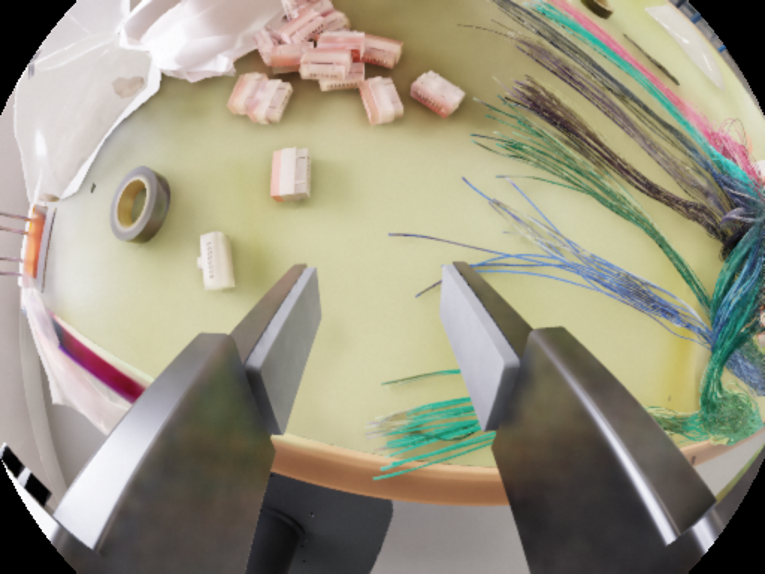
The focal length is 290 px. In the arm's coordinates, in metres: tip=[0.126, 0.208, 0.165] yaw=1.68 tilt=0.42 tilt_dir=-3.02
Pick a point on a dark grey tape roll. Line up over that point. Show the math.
Dark grey tape roll: pixel (151, 180)
Spot straight below the gripper: (380, 291)
Offset right in the image ≈ -0.163 m
Offset up in the image ≈ 0.082 m
Image right, in the arm's axes = (cos(yaw), sin(yaw)) = (cos(1.68), sin(1.68)) = (-0.109, 0.994)
Image up, in the arm's axes = (-sin(yaw), cos(yaw)) = (-0.994, -0.109)
Move = offset right × image right + offset up × image up = -0.163 × (-0.109, 0.994) + 0.082 × (-0.994, -0.109) = (-0.064, -0.171) m
New position = tip + move = (0.126, 0.208) + (-0.064, -0.171) = (0.062, 0.037) m
Length of the move = √((-0.064)² + (-0.171)²) = 0.183 m
Lined up to begin with (within 0.02 m)? 0.183 ≥ 0.02, so no
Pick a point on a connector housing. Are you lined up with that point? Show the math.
Connector housing: pixel (281, 62)
Spot straight below the gripper: (380, 291)
Offset right in the image ≈ -0.068 m
Offset up in the image ≈ 0.164 m
Image right, in the arm's axes = (cos(yaw), sin(yaw)) = (cos(1.68), sin(1.68)) = (-0.109, 0.994)
Image up, in the arm's axes = (-sin(yaw), cos(yaw)) = (-0.994, -0.109)
Move = offset right × image right + offset up × image up = -0.068 × (-0.109, 0.994) + 0.164 × (-0.994, -0.109) = (-0.156, -0.085) m
New position = tip + move = (0.126, 0.208) + (-0.156, -0.085) = (-0.030, 0.123) m
Length of the move = √((-0.156)² + (-0.085)²) = 0.178 m
Lined up (within 0.02 m)? 0.178 ≥ 0.02, so no
